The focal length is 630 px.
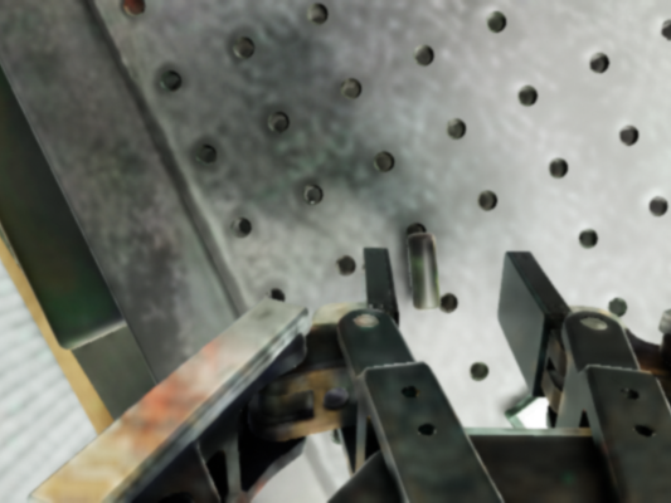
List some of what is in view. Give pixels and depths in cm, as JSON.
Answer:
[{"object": "small dark cylinder", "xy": [421, 289], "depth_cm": 19.6}]

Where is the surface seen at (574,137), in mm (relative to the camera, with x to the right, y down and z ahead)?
(78, -37, 201)

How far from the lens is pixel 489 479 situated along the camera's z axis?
3.19 inches

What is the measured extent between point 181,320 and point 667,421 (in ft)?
0.537

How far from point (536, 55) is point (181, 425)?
164mm

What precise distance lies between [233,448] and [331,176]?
0.113 meters

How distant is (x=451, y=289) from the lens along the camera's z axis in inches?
8.09

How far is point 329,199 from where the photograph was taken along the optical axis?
0.666ft

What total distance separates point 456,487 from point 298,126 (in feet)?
0.469

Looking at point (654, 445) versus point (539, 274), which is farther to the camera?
point (539, 274)

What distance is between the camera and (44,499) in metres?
0.079

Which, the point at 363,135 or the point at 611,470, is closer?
the point at 611,470

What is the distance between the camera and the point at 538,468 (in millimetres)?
92

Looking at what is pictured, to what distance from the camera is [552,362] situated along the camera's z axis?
0.449 feet

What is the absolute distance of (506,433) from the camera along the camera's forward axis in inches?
3.95

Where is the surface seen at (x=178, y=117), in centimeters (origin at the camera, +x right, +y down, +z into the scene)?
(-5.0, -4.2, 20.1)

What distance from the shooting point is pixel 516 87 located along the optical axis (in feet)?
0.656

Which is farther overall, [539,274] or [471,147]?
[471,147]
